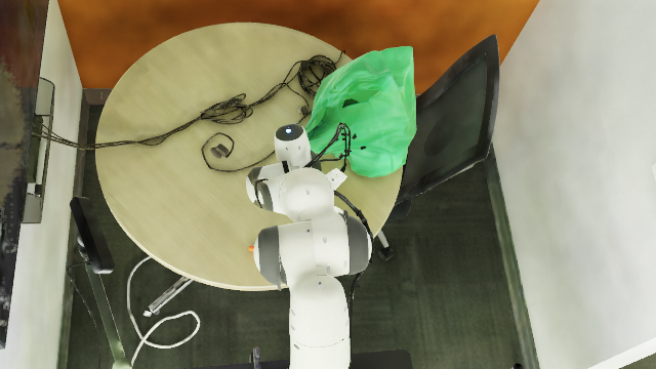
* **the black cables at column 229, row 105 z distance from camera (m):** 2.09
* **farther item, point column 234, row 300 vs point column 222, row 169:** point column 234, row 300
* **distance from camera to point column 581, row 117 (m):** 2.26
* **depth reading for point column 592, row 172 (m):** 2.19
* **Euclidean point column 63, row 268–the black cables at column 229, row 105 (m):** 0.88
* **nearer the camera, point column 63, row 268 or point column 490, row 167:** point column 63, row 268
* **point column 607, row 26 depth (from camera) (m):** 2.11
